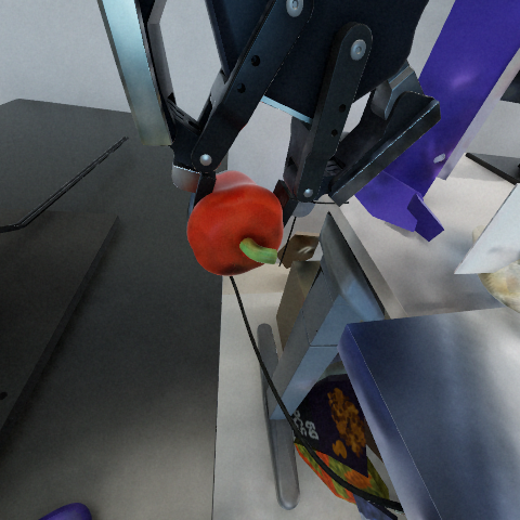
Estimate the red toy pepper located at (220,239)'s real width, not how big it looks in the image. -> 43 mm
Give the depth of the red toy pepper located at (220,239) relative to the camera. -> 110 mm
